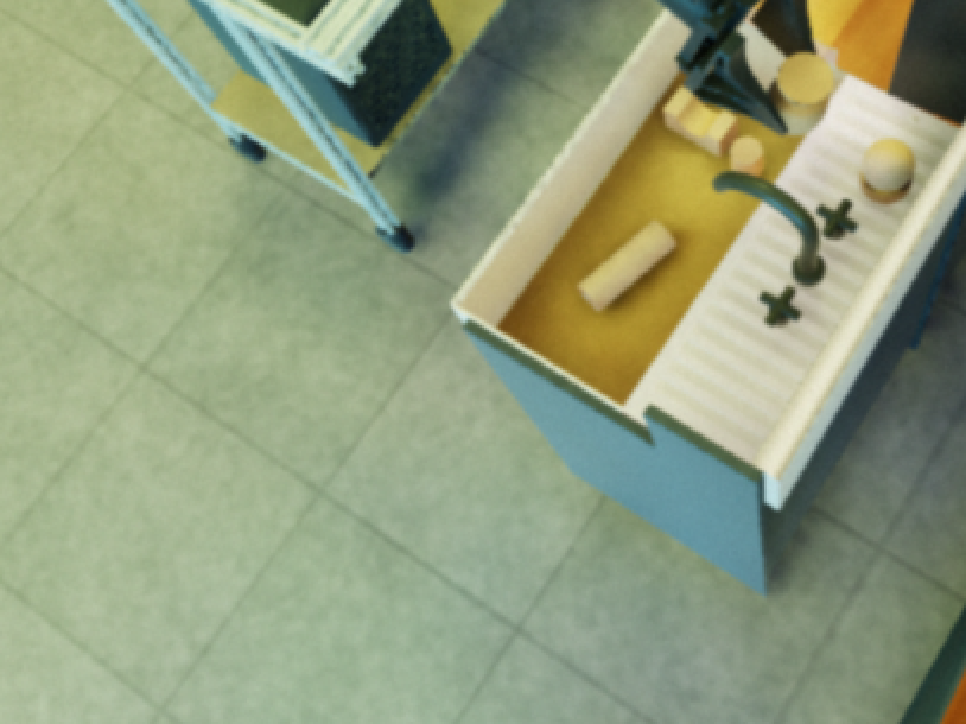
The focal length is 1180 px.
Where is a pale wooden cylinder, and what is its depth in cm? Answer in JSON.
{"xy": [634, 259], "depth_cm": 101.1}
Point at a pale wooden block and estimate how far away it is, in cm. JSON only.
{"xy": [722, 129], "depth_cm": 104.3}
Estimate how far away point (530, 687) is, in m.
1.358
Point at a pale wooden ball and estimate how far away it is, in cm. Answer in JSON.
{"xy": [888, 169], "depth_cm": 89.8}
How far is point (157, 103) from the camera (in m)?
1.686
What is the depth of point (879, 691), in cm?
131.9
